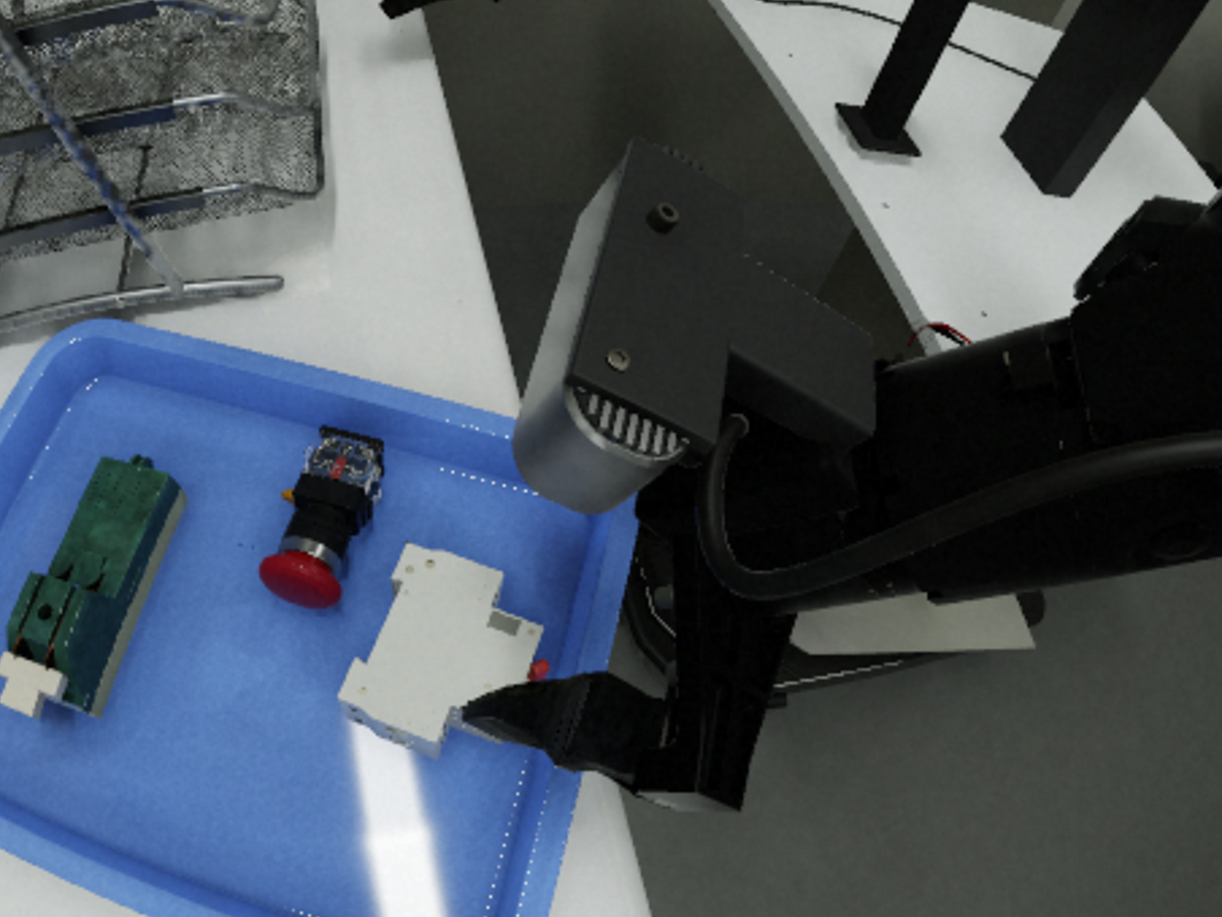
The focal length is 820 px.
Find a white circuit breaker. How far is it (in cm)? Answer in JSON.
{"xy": [444, 620], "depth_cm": 32.3}
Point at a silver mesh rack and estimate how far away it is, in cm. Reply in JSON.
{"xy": [20, 63], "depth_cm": 25.2}
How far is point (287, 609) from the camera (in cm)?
35.3
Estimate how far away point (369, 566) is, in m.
0.368
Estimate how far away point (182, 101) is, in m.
0.311
